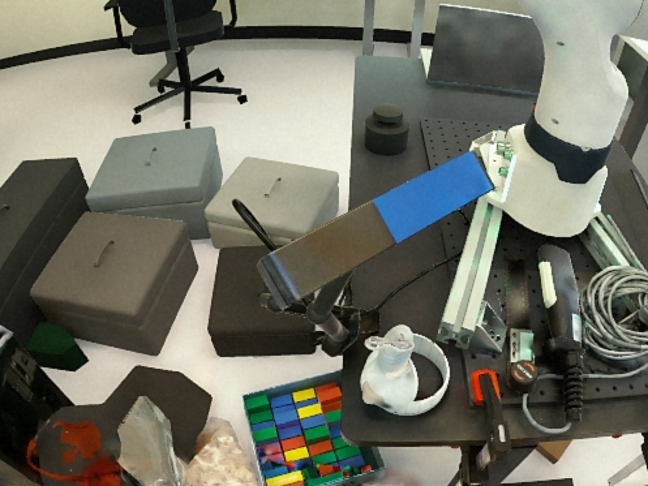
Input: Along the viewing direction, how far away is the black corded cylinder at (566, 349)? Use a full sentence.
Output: The z-distance from the camera to the black corded cylinder at (566, 349) is 18.6 inches.
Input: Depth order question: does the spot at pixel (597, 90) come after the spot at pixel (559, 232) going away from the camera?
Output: no
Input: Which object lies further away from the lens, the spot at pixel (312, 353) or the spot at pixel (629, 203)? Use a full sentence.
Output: Between the spot at pixel (312, 353) and the spot at pixel (629, 203), the object deeper in the scene is the spot at pixel (312, 353).
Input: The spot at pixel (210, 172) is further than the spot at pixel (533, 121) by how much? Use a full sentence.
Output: Behind the spot at pixel (533, 121), at a greater camera distance, sits the spot at pixel (210, 172), by 46.0 inches.
